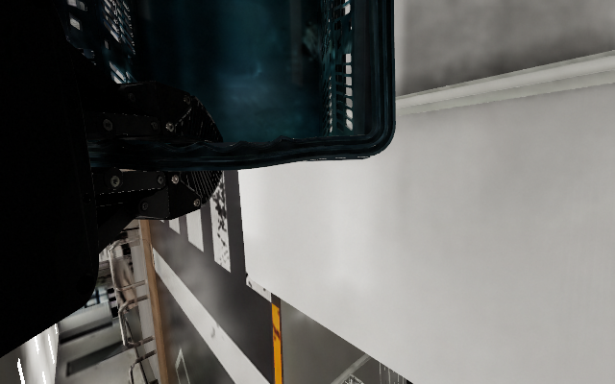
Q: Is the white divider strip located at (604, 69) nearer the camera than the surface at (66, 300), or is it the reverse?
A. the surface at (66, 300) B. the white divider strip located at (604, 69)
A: A
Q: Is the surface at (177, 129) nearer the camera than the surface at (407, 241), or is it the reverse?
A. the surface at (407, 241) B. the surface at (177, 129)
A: B
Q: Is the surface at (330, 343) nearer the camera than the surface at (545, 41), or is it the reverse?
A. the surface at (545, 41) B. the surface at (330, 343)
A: A
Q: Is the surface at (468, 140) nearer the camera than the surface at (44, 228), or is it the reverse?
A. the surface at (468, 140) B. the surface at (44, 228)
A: B
